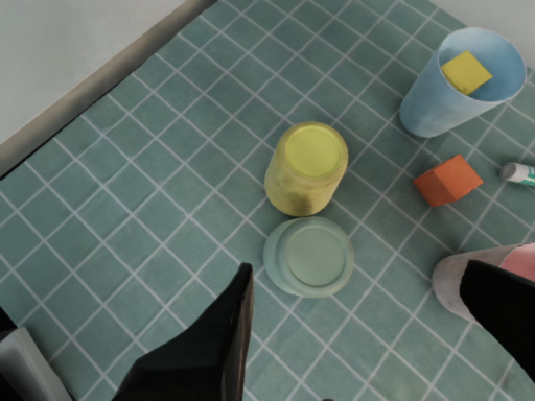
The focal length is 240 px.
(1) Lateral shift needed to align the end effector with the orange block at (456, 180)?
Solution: To line the gripper up with the orange block at (456, 180), it needs to move 0.135 metres to the right.
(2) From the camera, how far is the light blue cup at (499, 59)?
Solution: The range from the camera to the light blue cup at (499, 59) is 0.224 metres.
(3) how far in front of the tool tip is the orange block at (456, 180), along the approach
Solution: Along the gripper's pointing direction, the orange block at (456, 180) lies ahead of the fingertips by 0.128 metres.
